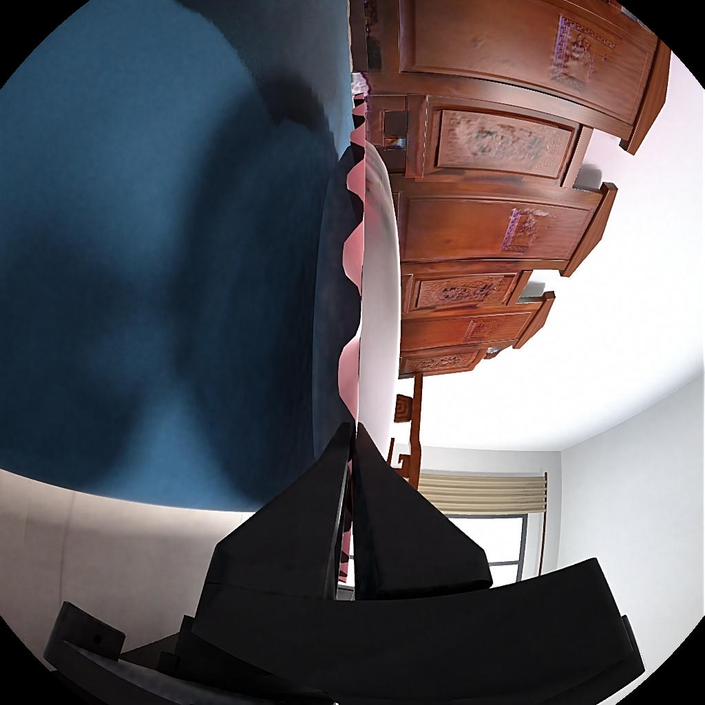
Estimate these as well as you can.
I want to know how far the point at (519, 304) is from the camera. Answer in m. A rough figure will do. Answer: The point at (519, 304) sits about 0.90 m away.
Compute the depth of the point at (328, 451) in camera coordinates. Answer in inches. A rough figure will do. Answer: The depth is 3 in.
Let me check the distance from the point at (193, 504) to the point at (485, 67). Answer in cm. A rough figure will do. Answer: The distance is about 65 cm.
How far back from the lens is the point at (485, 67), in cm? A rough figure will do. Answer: Roughly 30 cm.
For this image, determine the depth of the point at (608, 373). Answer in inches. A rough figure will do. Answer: The camera is 52 in from the point at (608, 373).
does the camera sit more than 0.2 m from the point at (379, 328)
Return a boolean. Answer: False
